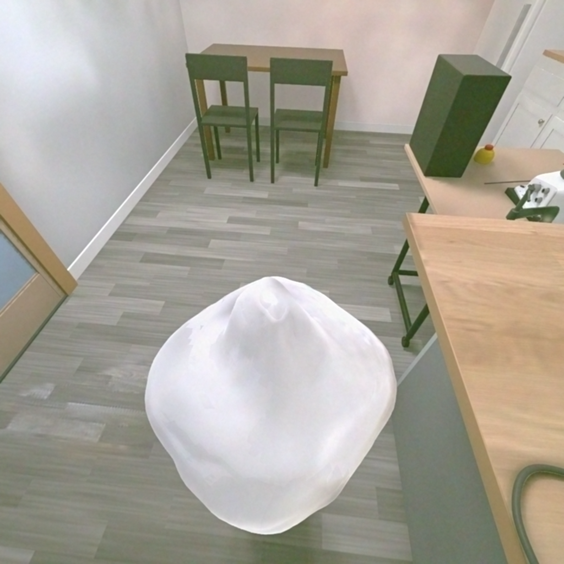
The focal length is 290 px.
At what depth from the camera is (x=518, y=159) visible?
110.1 cm

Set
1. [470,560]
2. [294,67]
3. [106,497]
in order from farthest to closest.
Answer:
[294,67]
[106,497]
[470,560]

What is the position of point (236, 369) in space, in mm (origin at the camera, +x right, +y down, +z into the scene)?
(-41, 79, 257)

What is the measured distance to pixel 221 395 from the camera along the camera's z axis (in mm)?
256

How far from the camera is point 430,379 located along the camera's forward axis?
89.8cm

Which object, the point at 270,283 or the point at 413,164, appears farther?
the point at 413,164

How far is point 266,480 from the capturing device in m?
0.229

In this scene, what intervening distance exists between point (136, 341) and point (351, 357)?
1.389 metres

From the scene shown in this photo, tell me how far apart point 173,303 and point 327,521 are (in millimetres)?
1184

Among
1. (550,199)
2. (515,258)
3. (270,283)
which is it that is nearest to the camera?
(270,283)

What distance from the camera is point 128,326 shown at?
1.465 meters

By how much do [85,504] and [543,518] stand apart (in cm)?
128.7

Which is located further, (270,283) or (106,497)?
(106,497)

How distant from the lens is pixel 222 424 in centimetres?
24.7

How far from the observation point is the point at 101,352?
53.78 inches

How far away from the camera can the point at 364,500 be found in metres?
1.010

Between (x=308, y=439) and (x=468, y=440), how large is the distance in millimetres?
668

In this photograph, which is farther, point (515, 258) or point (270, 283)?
point (515, 258)

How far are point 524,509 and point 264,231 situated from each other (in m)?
1.863

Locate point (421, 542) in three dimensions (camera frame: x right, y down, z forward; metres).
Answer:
(0.421, 0.787, 0.864)

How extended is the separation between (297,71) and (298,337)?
2.140 m

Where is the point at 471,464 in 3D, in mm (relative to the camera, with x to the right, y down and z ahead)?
(443, 426, 671)

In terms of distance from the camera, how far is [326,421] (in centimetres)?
24.6
